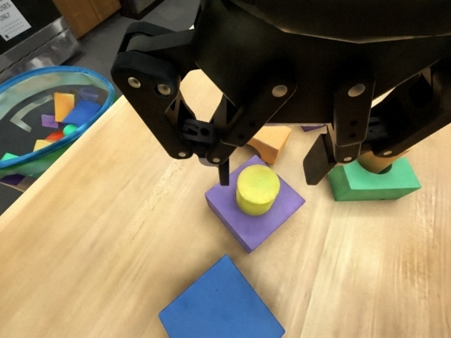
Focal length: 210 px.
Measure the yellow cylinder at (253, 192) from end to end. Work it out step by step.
Real size ≈ 5.1 cm
Edge pixels: (244, 212), (267, 166)
Size in the image = sqrt((267 - 244)^2 + (212 - 166)^2) = 51 px
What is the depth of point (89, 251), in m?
0.231
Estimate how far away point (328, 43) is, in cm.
6.2
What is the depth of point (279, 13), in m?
0.038
